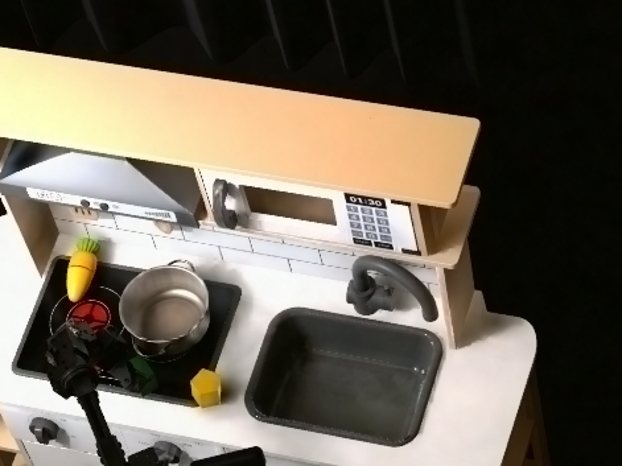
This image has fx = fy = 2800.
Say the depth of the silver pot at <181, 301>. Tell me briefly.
That's 3.79 metres.
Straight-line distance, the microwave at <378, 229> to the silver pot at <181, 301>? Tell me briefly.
~0.45 metres
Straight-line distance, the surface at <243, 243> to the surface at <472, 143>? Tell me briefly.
About 0.50 metres apart.
